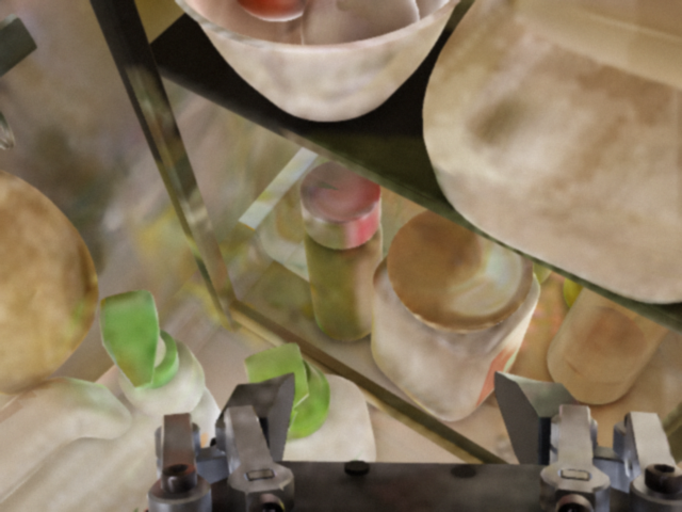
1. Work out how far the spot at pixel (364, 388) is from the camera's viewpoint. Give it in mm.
Maybe 542 mm.
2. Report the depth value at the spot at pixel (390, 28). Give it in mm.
312 mm from the camera.
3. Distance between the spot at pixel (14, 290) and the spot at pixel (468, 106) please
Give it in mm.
It comes to 221 mm.
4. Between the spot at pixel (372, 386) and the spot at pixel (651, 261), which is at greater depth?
Looks like the spot at pixel (372, 386).
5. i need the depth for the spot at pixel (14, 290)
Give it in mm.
Estimated at 333 mm.
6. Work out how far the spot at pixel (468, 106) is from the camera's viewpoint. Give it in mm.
The spot at pixel (468, 106) sits about 265 mm away.
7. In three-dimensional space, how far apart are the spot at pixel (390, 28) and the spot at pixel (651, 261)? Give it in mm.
roughly 145 mm
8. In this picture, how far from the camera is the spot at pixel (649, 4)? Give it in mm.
Looks like 250 mm.
